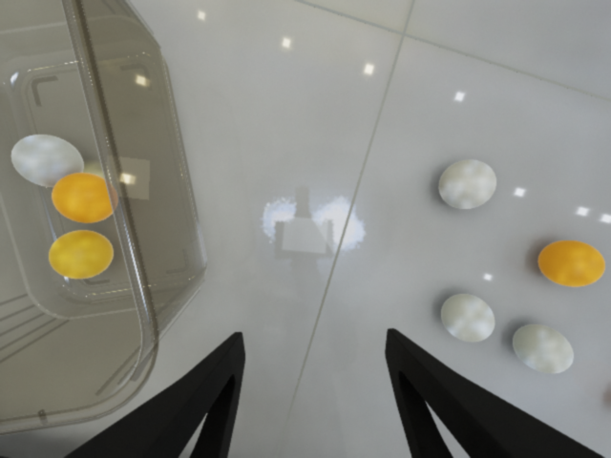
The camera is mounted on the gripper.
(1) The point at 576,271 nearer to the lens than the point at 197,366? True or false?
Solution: False.
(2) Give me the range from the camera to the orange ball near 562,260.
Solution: Approximately 21.1 cm.
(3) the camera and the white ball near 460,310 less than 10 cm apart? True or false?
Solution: False.
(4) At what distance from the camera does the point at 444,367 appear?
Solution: Approximately 6.9 cm.
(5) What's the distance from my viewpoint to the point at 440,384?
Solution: Approximately 6.2 cm.
